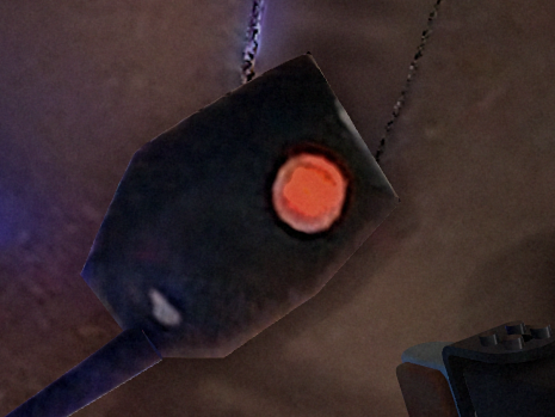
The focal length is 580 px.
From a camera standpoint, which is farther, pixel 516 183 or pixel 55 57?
pixel 516 183

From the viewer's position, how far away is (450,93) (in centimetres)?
22.0

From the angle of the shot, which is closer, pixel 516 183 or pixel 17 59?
pixel 17 59

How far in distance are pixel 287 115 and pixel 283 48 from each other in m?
0.045

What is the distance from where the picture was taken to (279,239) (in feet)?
0.607

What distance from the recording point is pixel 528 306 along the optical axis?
251 millimetres

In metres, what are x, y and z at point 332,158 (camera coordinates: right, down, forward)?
(0.017, -0.016, 0.181)

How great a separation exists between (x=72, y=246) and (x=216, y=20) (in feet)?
0.338

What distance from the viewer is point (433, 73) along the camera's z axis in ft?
0.711

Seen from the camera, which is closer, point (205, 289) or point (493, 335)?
point (493, 335)

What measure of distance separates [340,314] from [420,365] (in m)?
0.095

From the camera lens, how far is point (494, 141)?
0.746ft

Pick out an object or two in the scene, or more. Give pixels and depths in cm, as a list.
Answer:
- dark gadget [278, 140]: 17.5 cm

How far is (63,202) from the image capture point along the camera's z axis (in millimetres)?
217

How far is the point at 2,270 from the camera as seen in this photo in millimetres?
223

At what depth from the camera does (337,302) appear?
242mm

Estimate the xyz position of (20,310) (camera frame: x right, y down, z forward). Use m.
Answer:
(-0.103, 0.041, 0.229)

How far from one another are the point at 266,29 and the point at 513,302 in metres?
0.148
